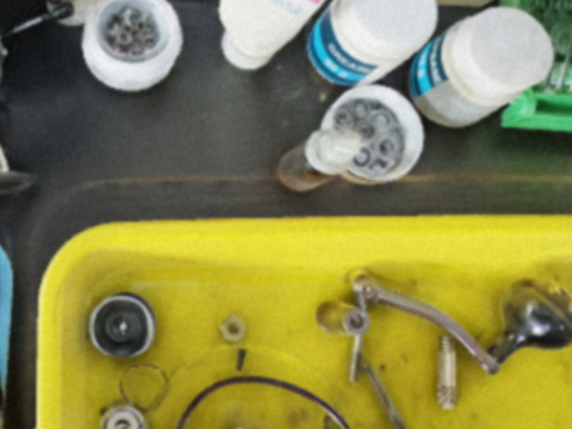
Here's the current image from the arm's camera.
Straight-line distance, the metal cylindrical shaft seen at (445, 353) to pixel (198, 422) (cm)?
12.4 centimetres
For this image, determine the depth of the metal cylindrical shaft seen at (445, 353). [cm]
34.5 centimetres
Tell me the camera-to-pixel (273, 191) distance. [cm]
34.0 centimetres
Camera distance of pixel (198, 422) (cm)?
31.3 centimetres
